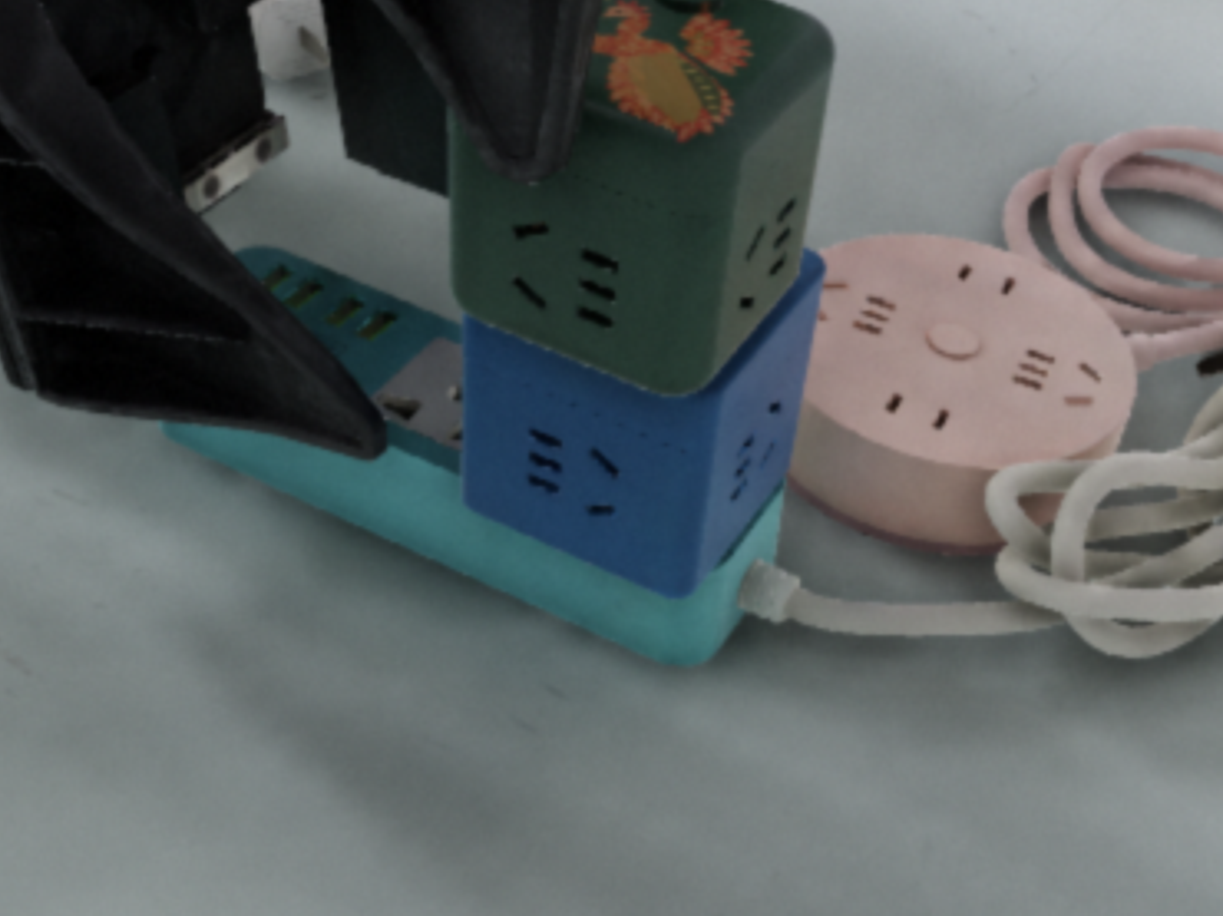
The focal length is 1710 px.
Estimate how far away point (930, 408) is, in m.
0.438
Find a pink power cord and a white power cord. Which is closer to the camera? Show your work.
Pink power cord: pixel (1204, 342), depth ~ 49.9 cm
White power cord: pixel (999, 616), depth ~ 40.6 cm
Compare the depths: 40.6 < 49.9
Answer: white power cord
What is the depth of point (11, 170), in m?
0.346
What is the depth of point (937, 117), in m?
0.594
